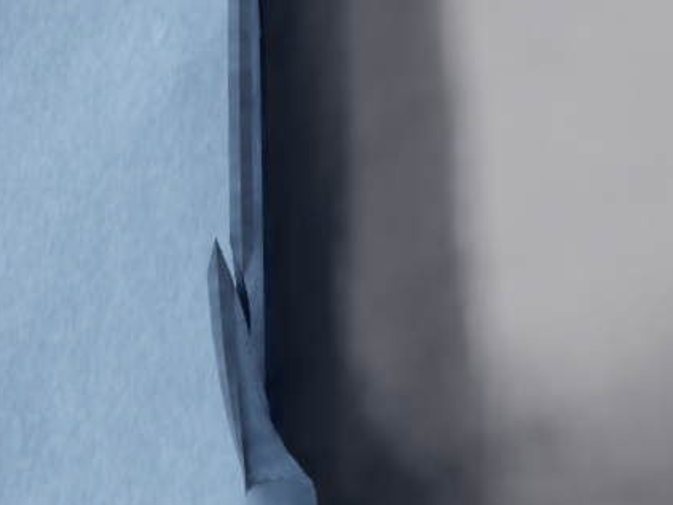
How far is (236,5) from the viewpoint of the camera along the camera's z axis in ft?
0.916

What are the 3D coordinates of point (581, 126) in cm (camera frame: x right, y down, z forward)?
(4.0, -2.1, 26.6)

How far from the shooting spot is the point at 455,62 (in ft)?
0.980

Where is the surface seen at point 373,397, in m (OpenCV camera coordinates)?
(0.007, 0.027, 0.298)

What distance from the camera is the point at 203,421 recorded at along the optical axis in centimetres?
33.9

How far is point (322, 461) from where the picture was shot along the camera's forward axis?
0.308m

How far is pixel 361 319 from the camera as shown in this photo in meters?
0.307

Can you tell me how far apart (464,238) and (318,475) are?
0.058 meters

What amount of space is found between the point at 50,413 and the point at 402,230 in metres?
0.140

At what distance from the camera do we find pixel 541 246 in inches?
10.54

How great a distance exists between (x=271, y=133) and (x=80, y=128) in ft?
0.317

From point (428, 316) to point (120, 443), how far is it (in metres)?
0.110

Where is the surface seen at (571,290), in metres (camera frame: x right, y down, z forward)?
(0.038, 0.006, 0.259)

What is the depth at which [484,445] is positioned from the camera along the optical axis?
26.9 cm

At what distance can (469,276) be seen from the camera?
282mm

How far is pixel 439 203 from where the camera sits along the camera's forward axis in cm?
29.4
